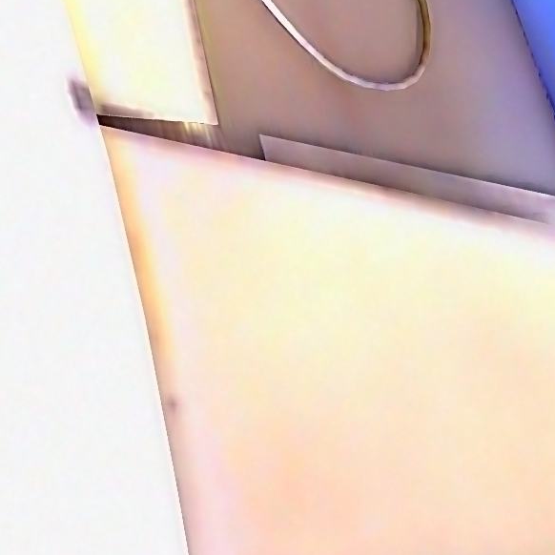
Question: What's the z-distance of the point at (452, 243) from the camera?
Options: 0.243m | 0.150m | 0.393m | 0.093m
Answer: 0.243m

Question: What's the 3D distance the point at (309, 402) to the point at (452, 243)?
Options: 0.112m | 0.058m | 0.030m | 0.217m
Answer: 0.058m

Question: Could you estimate how far the point at (398, 434) is from the camera?
Options: 0.098m | 0.213m | 0.145m | 0.314m
Answer: 0.213m

Question: Which is farther out, the point at (293, 173) or the point at (99, 408)?
Options: the point at (293, 173) | the point at (99, 408)
Answer: the point at (293, 173)

Question: What depth would a depth sensor at the camera report for the point at (309, 402)?
Options: 0.098m | 0.203m
Answer: 0.203m

Question: Where along the depth axis is the point at (16, 105), counting from the camera?
Options: 0.290m | 0.452m | 0.704m | 0.186m
Answer: 0.186m

Question: Give me the depth of the point at (236, 443).
Options: 0.190m | 0.325m
Answer: 0.190m

Question: If I drew a straight line from the point at (236, 443) to the point at (398, 434), how long would it be?
Options: 0.061m | 0.023m | 0.100m | 0.037m
Answer: 0.037m

